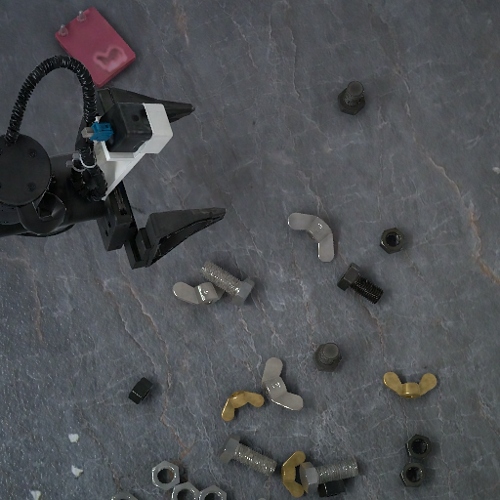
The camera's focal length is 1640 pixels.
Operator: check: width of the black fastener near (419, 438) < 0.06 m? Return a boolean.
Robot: True
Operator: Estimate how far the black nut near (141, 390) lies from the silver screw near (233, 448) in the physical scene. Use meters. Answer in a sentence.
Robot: The actual distance between the silver screw near (233, 448) and the black nut near (141, 390) is close to 0.10 m.
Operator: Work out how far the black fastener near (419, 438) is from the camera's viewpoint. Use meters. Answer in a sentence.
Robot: The camera depth at the black fastener near (419, 438) is 1.46 m.
